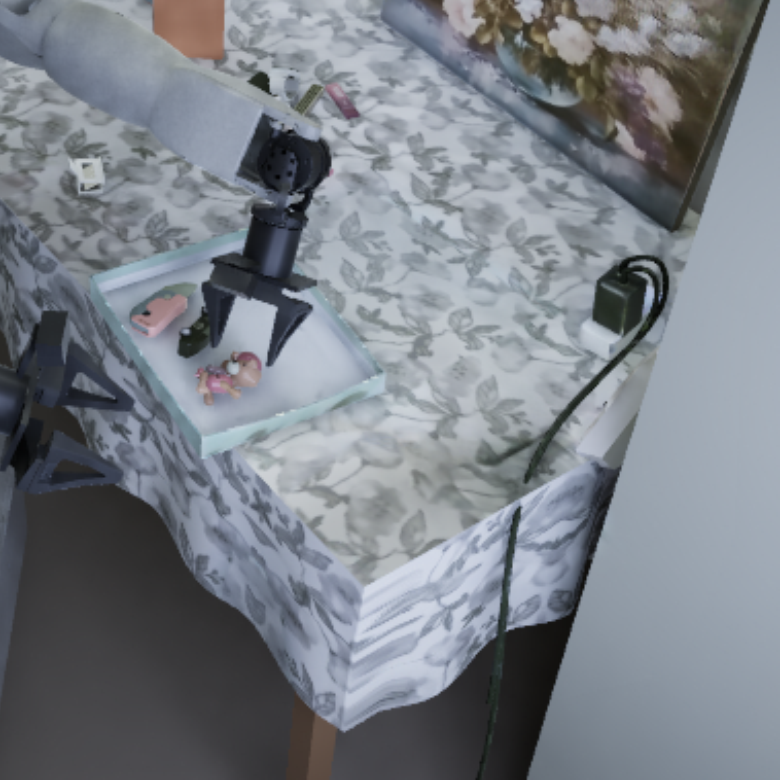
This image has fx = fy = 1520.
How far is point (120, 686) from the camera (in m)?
2.293
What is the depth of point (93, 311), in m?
1.819
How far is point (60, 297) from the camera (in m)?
1.892
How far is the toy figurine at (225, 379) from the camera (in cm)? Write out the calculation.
Physical size ≈ 7.8 cm
Edges: (198, 393), (260, 363)
Apparent size = √((260 - 198)² + (393 - 363)²) = 69 px
Distance from the camera = focal length × physical size / apparent size = 1520 × 7.8 / 69 = 171.8 cm
